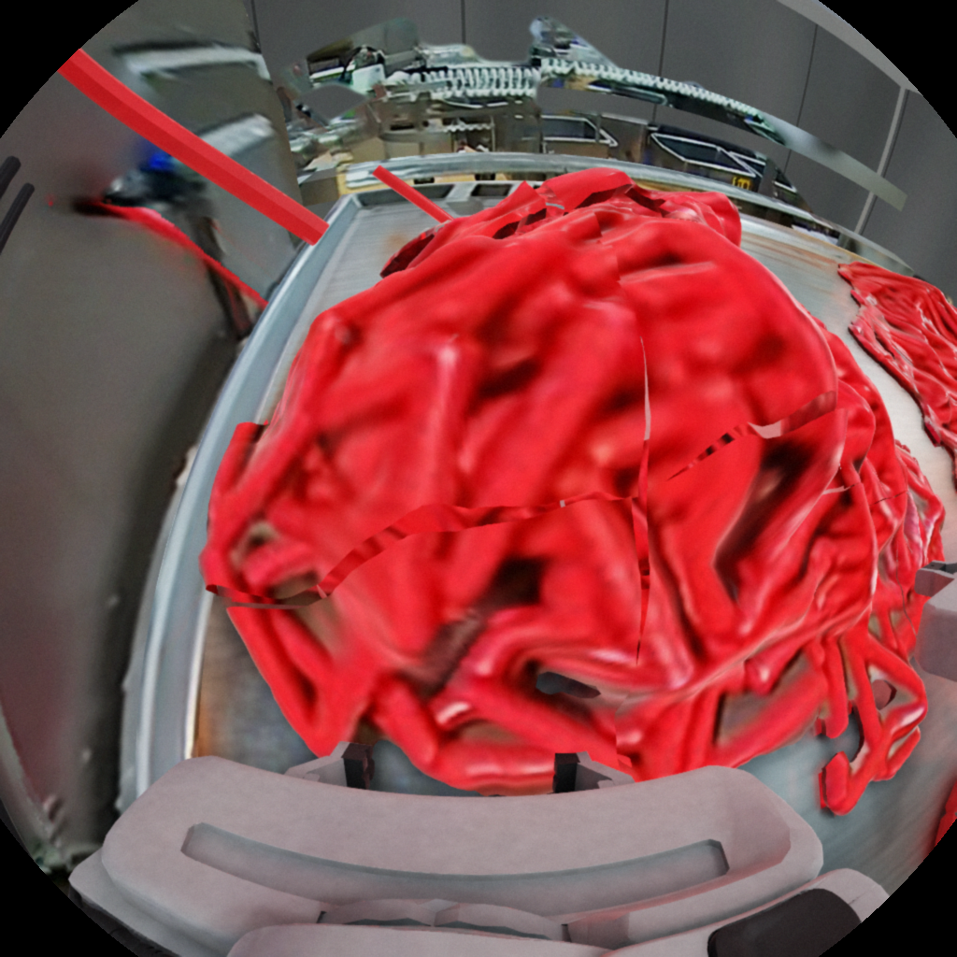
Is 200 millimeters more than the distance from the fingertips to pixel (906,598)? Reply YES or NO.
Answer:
NO
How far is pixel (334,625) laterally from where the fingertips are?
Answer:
Left: 56 millimeters
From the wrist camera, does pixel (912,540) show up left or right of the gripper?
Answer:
Right
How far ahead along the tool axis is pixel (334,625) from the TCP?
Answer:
7 millimeters
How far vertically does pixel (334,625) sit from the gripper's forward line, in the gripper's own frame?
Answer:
Up: 61 millimeters
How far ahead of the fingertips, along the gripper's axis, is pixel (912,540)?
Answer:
15 millimeters
